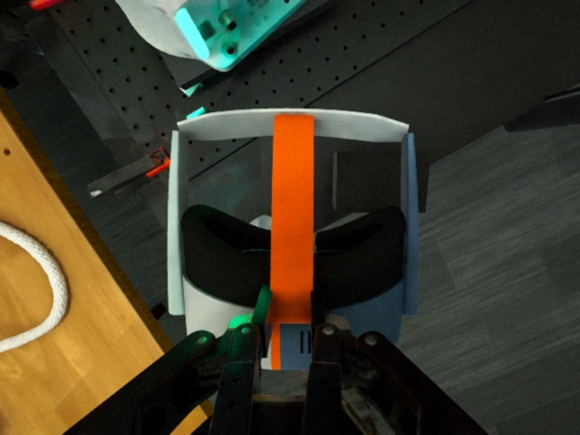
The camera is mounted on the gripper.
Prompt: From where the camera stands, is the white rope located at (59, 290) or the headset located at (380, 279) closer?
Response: The headset.

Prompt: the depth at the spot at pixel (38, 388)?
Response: 0.484m.

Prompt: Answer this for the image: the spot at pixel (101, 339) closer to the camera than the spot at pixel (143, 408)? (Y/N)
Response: N.

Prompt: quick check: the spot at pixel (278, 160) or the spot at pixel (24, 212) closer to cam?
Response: The spot at pixel (278, 160).

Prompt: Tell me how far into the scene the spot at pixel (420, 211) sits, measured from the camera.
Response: 0.330m.

